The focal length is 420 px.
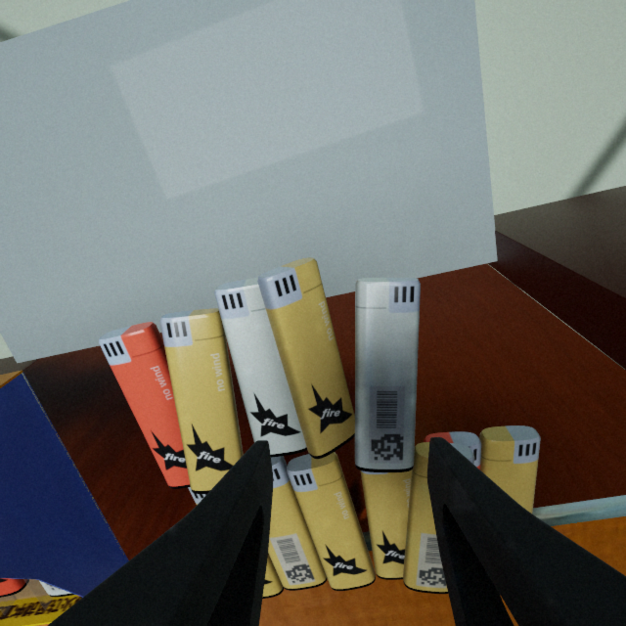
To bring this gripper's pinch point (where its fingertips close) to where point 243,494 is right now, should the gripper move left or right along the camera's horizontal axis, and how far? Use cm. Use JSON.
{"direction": "left", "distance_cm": 2.2}

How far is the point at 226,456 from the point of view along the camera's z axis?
18.3 cm

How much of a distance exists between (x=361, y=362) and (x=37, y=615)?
23.8cm

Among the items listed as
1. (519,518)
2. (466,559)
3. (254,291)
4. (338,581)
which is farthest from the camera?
(338,581)

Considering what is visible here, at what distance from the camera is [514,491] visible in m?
0.19

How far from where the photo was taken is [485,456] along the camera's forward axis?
0.19 m

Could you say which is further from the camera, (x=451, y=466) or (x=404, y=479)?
(x=404, y=479)

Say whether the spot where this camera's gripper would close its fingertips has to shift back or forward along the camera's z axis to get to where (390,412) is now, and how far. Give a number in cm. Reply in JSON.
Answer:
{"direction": "forward", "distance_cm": 6.5}

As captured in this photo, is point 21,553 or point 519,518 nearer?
point 519,518

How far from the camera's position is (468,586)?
0.08 m

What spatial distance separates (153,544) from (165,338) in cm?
11.5

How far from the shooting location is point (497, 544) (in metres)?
0.06

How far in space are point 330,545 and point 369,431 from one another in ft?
0.25

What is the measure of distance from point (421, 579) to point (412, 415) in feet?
0.30

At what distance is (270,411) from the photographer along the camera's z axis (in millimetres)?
182

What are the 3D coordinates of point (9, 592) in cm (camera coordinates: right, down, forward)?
(-16.5, 15.2, 23.0)

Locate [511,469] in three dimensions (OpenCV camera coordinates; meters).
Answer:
(0.087, 0.069, 0.187)

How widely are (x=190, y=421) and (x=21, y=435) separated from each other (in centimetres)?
7.7

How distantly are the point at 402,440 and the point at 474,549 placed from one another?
102 millimetres

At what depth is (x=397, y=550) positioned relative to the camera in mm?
208

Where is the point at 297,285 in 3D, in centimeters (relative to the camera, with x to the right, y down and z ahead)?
(-0.6, -1.0, 15.7)

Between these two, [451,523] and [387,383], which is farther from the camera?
[387,383]

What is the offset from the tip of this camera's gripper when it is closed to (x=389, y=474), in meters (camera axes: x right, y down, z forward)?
(0.026, 0.037, 0.085)

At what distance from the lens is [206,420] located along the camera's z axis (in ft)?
0.58

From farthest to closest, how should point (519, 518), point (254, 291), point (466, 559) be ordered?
point (254, 291) > point (466, 559) > point (519, 518)

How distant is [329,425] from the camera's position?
0.576 feet

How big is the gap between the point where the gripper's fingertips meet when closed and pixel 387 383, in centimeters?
6.6
